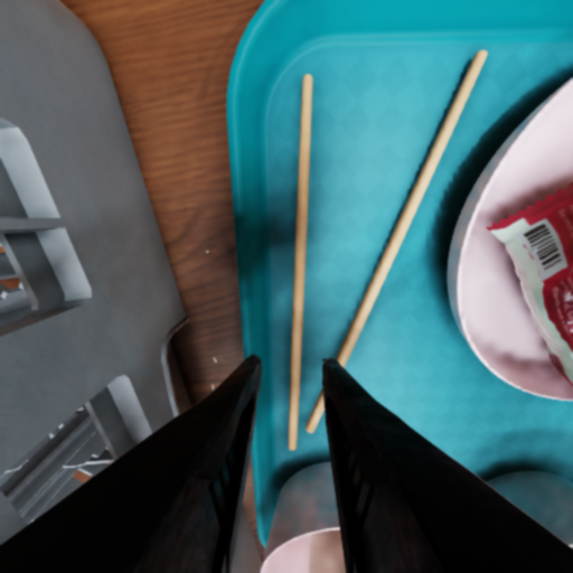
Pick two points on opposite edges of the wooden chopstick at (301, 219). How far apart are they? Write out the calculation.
Real span ≈ 23.4 cm
Edges: (292, 449), (307, 74)
Span in pixels = √((307 - 292)² + (449 - 74)²) = 375 px
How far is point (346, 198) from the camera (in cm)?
12.0
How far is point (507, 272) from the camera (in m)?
0.127
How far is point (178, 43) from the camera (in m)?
0.105
